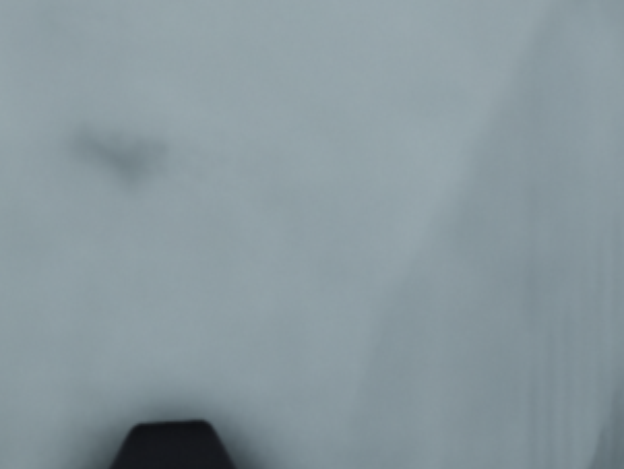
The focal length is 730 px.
<question>How far into the scene is point (437, 288), counting from the camera?
(a) 33 mm
(b) 110 mm
(c) 60 mm
(d) 200 mm</question>
<answer>(b) 110 mm</answer>
<question>How far into the scene is point (453, 182), counting from the camera?
(a) 115 mm
(b) 186 mm
(c) 302 mm</question>
<answer>(a) 115 mm</answer>
<question>How far into the scene is point (143, 176), counting from the camera?
(a) 62 mm
(b) 99 mm
(c) 39 mm
(d) 24 mm</question>
<answer>(b) 99 mm</answer>
<question>How far into the scene is point (153, 7), counting from the camera?
(a) 154 mm
(b) 109 mm</question>
<answer>(b) 109 mm</answer>
<question>How far into the scene is point (401, 257), counting from the camera?
(a) 107 mm
(b) 54 mm</question>
<answer>(a) 107 mm</answer>
<question>How far into the scene is point (372, 172), counting from the camera?
(a) 110 mm
(b) 52 mm</question>
<answer>(a) 110 mm</answer>
<question>What is the Euclidean distance between point (143, 176) and point (437, 288)?
(a) 45 mm
(b) 78 mm
(c) 239 mm
(d) 137 mm</question>
<answer>(a) 45 mm</answer>
<question>Quick one: depth of point (234, 358)?
(a) 96 mm
(b) 48 mm</question>
<answer>(a) 96 mm</answer>
